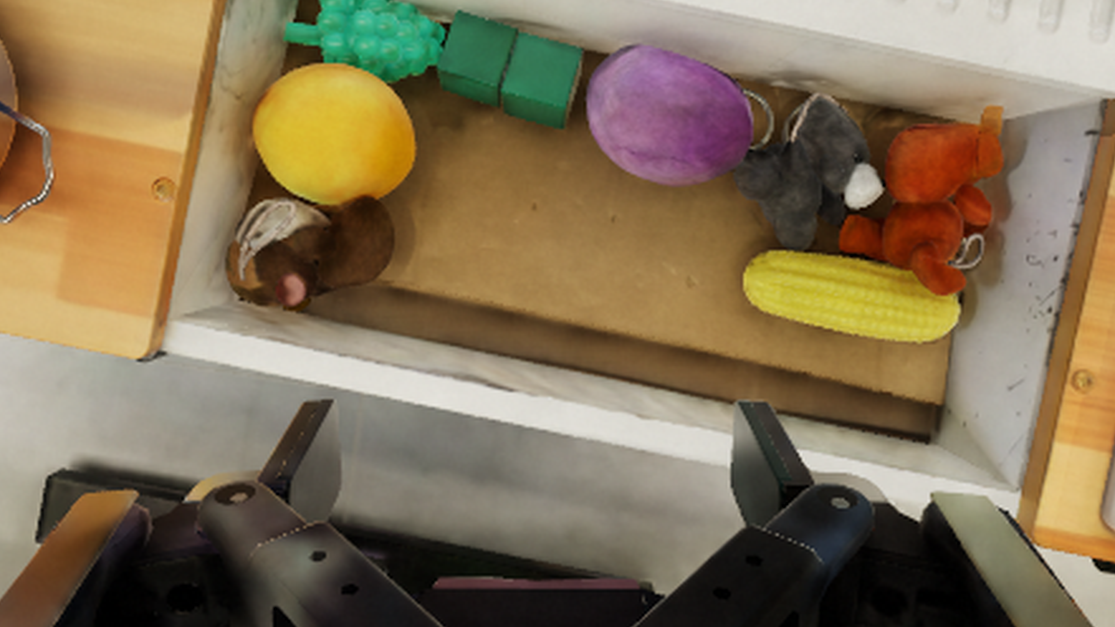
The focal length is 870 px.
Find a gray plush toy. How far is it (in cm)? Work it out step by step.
Position in the image: (790, 200)
Edge pixels: (763, 211), (861, 133)
Apparent size = √((861 - 763)² + (211 - 133)²) = 125 px
Actual size ≈ 5.3 cm
Depth = focal length × actual size / apparent size = 870 × 5.3 / 125 = 36.9 cm
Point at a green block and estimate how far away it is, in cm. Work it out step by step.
Position in the image: (544, 99)
Edge pixels: (530, 121), (552, 40)
Apparent size = √((552 - 530)² + (121 - 40)²) = 84 px
Actual size ≈ 3.9 cm
Depth = focal length × actual size / apparent size = 870 × 3.9 / 84 = 40.4 cm
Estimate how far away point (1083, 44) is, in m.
0.311
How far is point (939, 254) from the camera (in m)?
0.370
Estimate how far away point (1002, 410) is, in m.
0.348
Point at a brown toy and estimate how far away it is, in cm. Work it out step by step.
Position in the image: (307, 259)
Edge pixels: (225, 256), (393, 252)
Apparent size = √((393 - 225)² + (256 - 252)²) = 168 px
Actual size ≈ 7.1 cm
Depth = focal length × actual size / apparent size = 870 × 7.1 / 168 = 36.8 cm
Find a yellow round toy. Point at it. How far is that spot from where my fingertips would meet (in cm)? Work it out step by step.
Where the fingertips would meet: pixel (535, 421), depth ≈ 20.4 cm
Yellow round toy: pixel (302, 142), depth ≈ 34.5 cm
Ahead = object depth - fingertip depth = 34.5 - 20.4 = 14.1 cm
Right of the fingertips ≈ -9.2 cm
Down from the fingertips ≈ -8.1 cm
Total distance = √(ahead² + right² + down²) = √(14.1² + (-9.2)² + (-8.1)²) = 18.7 cm
